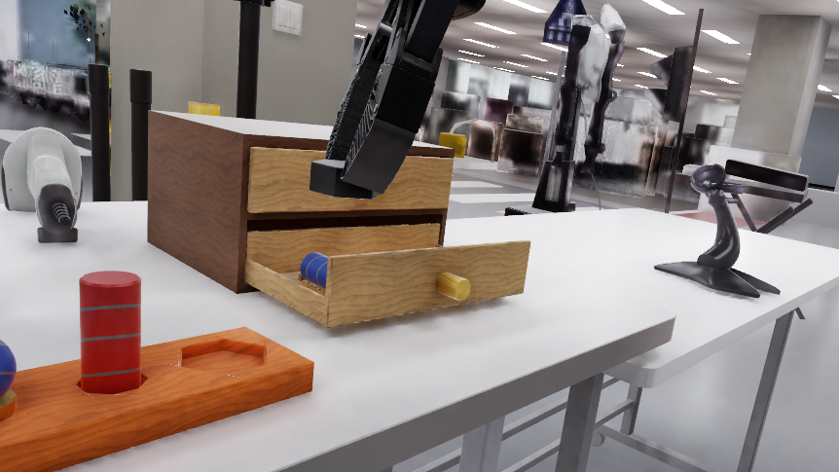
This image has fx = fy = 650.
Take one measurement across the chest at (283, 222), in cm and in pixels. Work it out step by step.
Real size ~ 34.8 cm
Edge pixels: (147, 210), (530, 244)
Apparent size = sqrt((530 - 147)**2 + (244 - 210)**2) = 385 px
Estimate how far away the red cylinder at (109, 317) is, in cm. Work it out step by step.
Real size ~ 5.5 cm
Edge pixels: (109, 270), (109, 394)
Apparent size = 394 - 270 = 124 px
Distance from the camera = focal length * real size / apparent size = 650 * 5.5 / 124 = 28.8 cm
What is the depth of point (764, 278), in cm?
107.3
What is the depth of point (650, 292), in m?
0.875
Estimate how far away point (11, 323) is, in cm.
39.4
